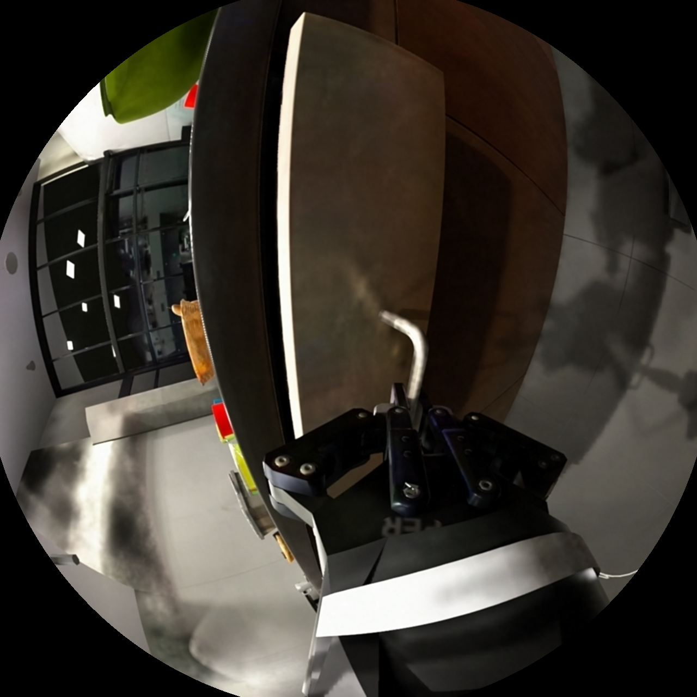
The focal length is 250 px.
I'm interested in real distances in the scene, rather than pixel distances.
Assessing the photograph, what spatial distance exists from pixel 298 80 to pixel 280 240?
85 mm

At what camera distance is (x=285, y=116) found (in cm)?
8.1

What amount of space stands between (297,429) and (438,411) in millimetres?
102

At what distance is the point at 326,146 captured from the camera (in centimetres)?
9.1

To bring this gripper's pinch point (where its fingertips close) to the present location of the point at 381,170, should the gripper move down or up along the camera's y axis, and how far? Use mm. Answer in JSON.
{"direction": "up", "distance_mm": 128}

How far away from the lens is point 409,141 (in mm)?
109

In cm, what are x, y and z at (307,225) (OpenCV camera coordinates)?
(-1.9, -5.7, 10.6)

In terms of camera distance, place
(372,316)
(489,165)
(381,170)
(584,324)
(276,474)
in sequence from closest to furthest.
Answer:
1. (276,474)
2. (381,170)
3. (372,316)
4. (489,165)
5. (584,324)

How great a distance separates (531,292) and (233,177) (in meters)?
0.574

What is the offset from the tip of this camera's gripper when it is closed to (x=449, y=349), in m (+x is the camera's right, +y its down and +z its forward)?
(0.097, -0.031, 0.154)

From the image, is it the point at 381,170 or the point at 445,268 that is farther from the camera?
the point at 445,268

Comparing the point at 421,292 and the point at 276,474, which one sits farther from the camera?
the point at 421,292

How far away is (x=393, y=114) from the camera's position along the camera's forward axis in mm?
96

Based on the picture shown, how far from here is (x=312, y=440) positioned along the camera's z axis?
0.313ft

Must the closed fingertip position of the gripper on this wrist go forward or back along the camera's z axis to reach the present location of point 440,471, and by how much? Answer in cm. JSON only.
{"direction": "back", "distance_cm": 8.5}

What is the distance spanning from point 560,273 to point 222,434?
1.091 m

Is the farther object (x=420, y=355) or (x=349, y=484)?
(x=349, y=484)

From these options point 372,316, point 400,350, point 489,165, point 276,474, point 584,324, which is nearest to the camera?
point 276,474

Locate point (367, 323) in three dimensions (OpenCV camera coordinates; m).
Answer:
(0.011, -0.015, 0.151)

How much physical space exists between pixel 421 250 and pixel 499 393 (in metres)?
0.583

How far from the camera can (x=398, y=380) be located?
0.194 m

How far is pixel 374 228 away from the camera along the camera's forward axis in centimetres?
12.5

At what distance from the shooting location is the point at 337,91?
7.7cm

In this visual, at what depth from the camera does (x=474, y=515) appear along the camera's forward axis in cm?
5.7

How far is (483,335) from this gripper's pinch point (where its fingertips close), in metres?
0.275

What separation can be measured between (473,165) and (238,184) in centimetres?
25.5

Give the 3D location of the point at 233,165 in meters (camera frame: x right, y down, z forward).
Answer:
(-0.060, -0.095, 0.097)
